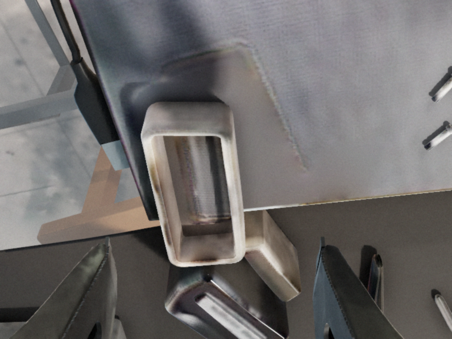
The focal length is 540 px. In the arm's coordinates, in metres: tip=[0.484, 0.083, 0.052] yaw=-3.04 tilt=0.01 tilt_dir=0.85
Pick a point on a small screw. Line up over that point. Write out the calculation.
Small screw: at (446, 86)
Spot straight below the gripper: (217, 148)
Offset right in the picture ≈ 0.067 m
Offset up in the picture ≈ 0.024 m
Picture right, in the arm's axes = (cos(yaw), sin(yaw)) = (cos(-3.04), sin(-3.04)) = (-0.995, -0.101)
Picture up, in the arm's axes = (-sin(yaw), cos(yaw)) = (0.101, -0.995)
Move = offset right × picture right + offset up × picture up = 0.067 × (-0.995, -0.101) + 0.024 × (0.101, -0.995) = (-0.064, -0.031) m
Goal = tip + move = (0.484, 0.083) + (-0.064, -0.031) = (0.420, 0.052) m
Length of the move = √((-0.064)² + (-0.031)²) = 0.071 m
Lined up before moving (within 0.02 m)? 0.071 ≥ 0.02, so no
